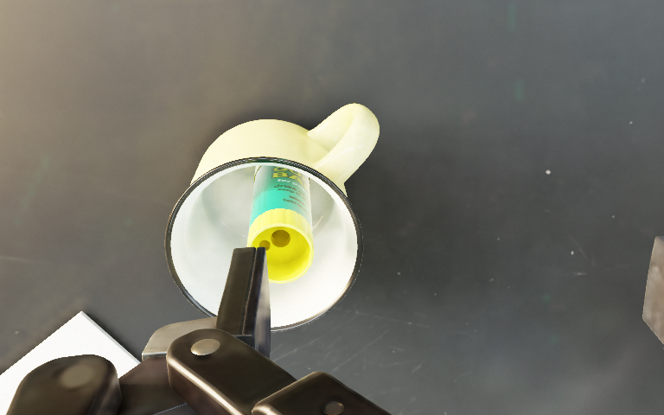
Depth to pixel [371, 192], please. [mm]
436 millimetres

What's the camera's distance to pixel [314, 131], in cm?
39.7 centimetres

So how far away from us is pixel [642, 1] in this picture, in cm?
40.0 centimetres

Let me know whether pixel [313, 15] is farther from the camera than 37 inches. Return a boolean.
false

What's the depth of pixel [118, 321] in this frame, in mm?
461 millimetres

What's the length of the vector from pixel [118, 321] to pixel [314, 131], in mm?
183 millimetres

